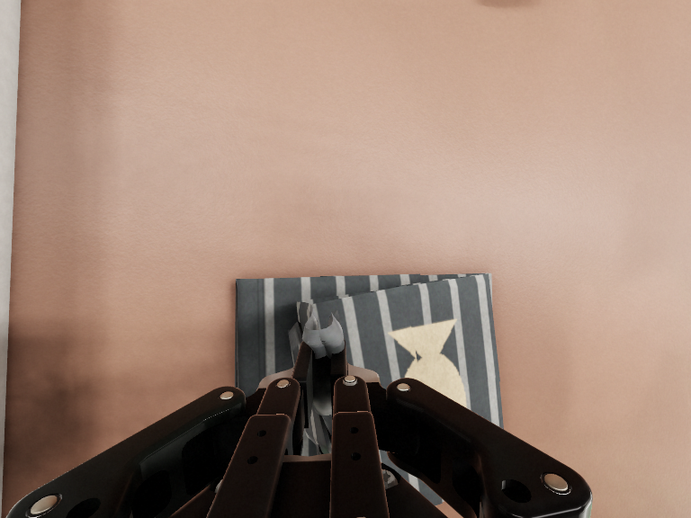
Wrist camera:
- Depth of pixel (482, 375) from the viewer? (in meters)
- 0.258 m
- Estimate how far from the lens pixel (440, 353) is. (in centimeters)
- 24.7 cm
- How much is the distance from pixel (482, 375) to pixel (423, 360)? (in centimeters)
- 5.6 cm
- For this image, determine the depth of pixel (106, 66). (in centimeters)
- 21.5 cm
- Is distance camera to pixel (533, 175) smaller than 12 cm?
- Nope
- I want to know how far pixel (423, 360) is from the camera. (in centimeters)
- 24.3 cm
